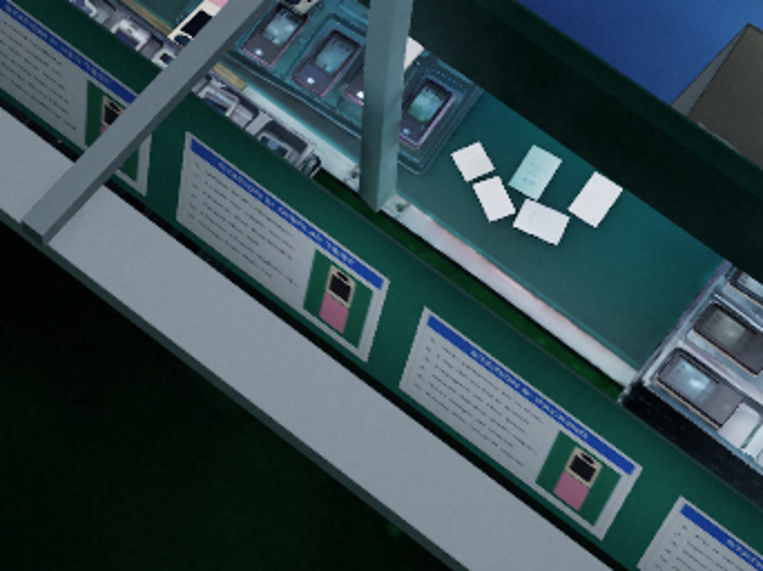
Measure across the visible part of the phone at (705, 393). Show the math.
Physical size ≈ 10.8 cm
Opposite edges: (665, 364), (732, 414)
Size in pixels = sqrt((732 - 665)^2 + (414 - 364)^2) = 84 px
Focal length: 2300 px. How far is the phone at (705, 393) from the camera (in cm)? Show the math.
Distance = focal length * physical size / size in pixels = 2300 * 10.8 / 84 = 295.7 cm
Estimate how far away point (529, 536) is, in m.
2.244
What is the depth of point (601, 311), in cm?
323.1
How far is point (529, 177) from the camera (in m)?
3.317
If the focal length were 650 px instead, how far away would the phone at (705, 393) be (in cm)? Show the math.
Distance = focal length * physical size / size in pixels = 650 * 10.8 / 84 = 83.6 cm
